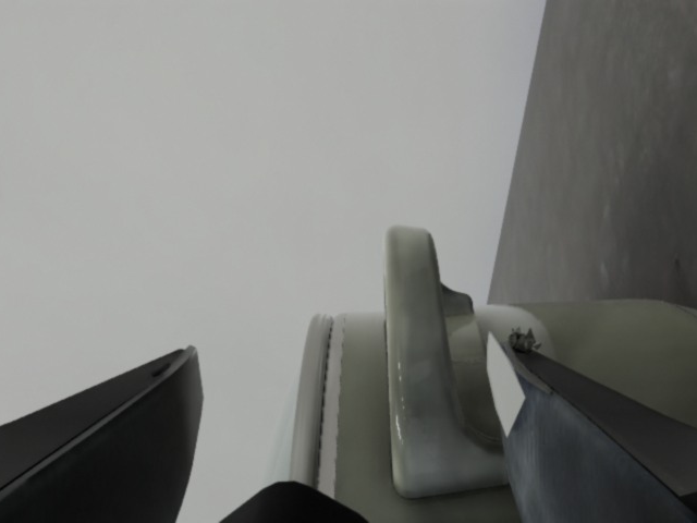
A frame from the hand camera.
How far back from the lens is the clear glass lid located at (297, 409)? (Unit: centimetres) Round it.

16 cm

How far back from the lens is the spot at (414, 269)? (Unit: centimetres) Round it.

15 cm

How far back from the lens is the spot at (88, 81)? (Unit: centimetres) Round it.

56 cm

How far back from the lens is the spot at (146, 329)? (Unit: centimetres) Round it.

76 cm

How far back from the lens is the spot at (316, 174)? (Unit: centimetres) Round it.

62 cm

